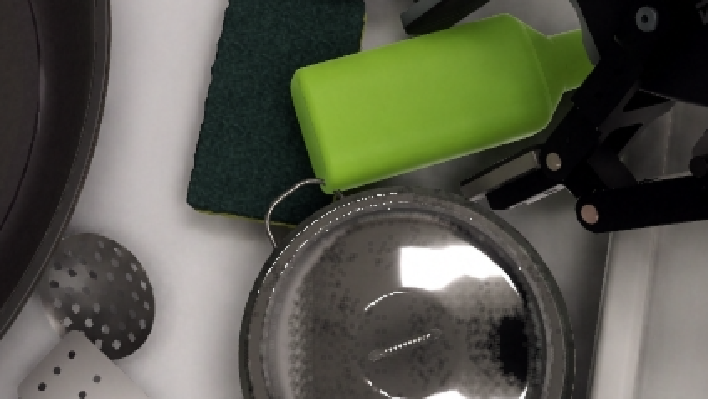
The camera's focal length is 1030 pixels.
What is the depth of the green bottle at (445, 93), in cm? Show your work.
Real size ≈ 9.3 cm
Opposite edges: (303, 134), (563, 60)
Size in pixels = √((563 − 303)² + (134 − 60)²) = 270 px
Depth = focal length × real size ÷ size in pixels = 1030 × 9.3 ÷ 270 = 35.5 cm
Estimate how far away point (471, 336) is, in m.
0.314
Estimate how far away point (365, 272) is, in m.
0.322
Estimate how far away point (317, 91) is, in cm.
33.5
